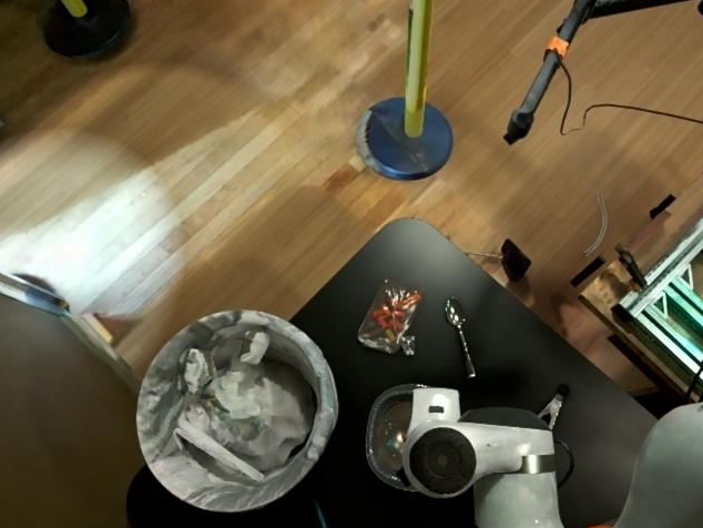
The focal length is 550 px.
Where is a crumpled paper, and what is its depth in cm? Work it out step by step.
Position in the image: (253, 398)
Endpoints: (188, 352), (294, 448)
Size in the image = sqrt((294 - 188)^2 + (448 - 352)^2) = 143 px
Physical size: about 22.3 cm
Distance from the camera = focal length * physical size / size in the image = 550 * 22.3 / 143 = 85.8 cm
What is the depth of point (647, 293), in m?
1.02
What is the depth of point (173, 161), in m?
1.95
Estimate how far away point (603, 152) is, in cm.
195.3
